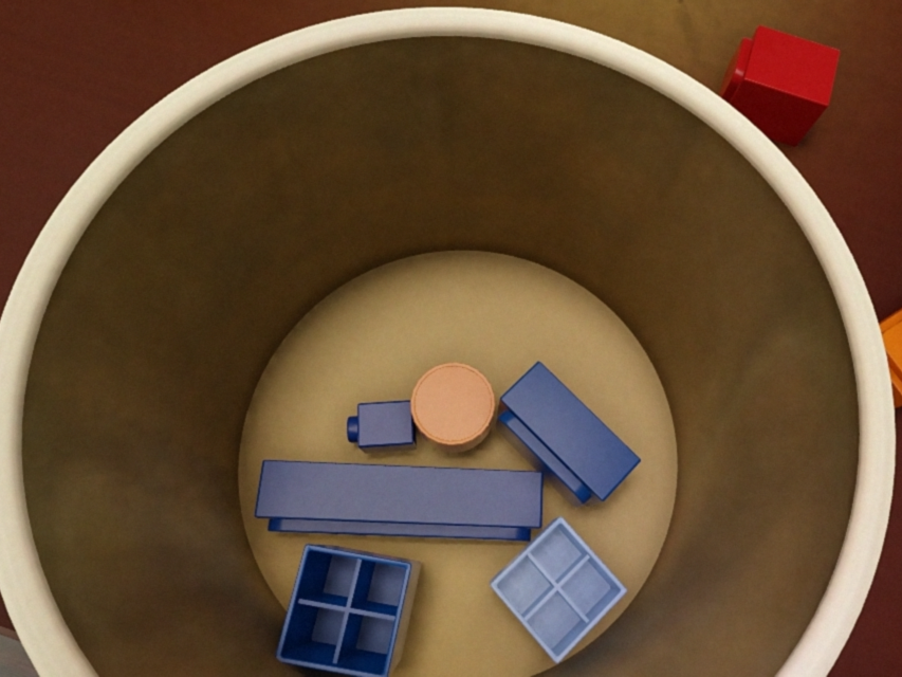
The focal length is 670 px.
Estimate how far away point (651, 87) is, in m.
0.154
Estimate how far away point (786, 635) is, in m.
0.128
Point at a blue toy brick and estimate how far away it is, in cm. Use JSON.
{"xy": [339, 624], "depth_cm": 22.1}
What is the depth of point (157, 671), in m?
0.130
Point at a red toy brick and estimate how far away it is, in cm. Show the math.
Location: (760, 71)
Edge pixels: (726, 70), (828, 102)
Size in pixels = √((828 − 726)² + (102 − 70)²) = 107 px
Real size ≈ 4.9 cm
Depth = focal length × real size ÷ size in pixels = 670 × 4.9 ÷ 107 = 30.7 cm
